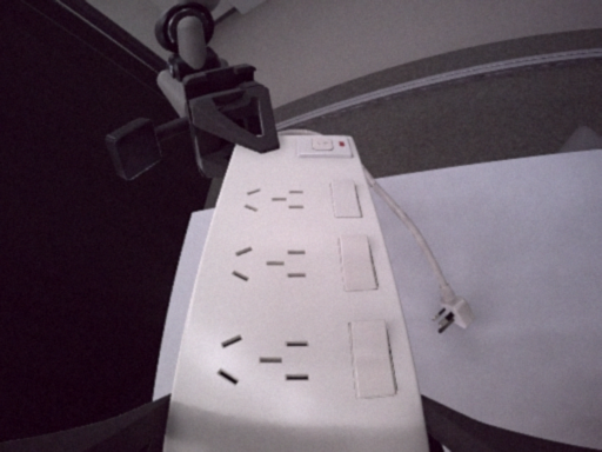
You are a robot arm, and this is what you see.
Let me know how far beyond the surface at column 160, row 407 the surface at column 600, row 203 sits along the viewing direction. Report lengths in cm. 16
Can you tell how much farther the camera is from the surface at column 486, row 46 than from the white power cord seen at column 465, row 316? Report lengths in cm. 82
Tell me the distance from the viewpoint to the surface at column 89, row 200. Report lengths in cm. 123
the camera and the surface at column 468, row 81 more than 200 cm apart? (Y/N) N.
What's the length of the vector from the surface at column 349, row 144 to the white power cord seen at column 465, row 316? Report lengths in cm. 20
